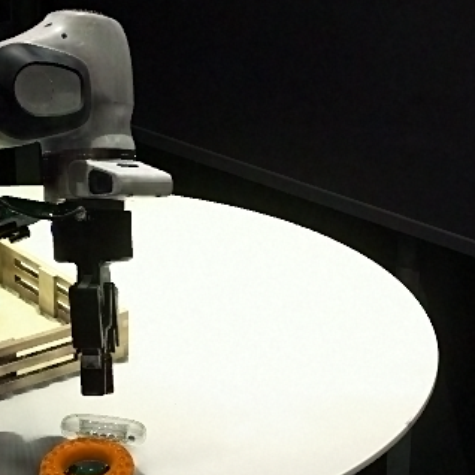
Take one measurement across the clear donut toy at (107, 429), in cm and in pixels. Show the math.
True size: about 8.1 cm
Edge pixels: (61, 423), (146, 435)
Size in the image = sqrt((146 - 61)^2 + (435 - 423)^2) = 86 px
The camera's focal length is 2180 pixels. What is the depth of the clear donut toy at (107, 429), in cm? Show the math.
Distance from the camera = focal length * true size / size in the image = 2180 * 8.1 / 86 = 205.3 cm
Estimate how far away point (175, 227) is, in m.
2.642
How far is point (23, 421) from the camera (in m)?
2.166
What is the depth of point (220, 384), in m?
2.245
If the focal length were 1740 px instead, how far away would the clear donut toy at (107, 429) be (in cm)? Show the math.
Distance from the camera = focal length * true size / size in the image = 1740 * 8.1 / 86 = 163.9 cm
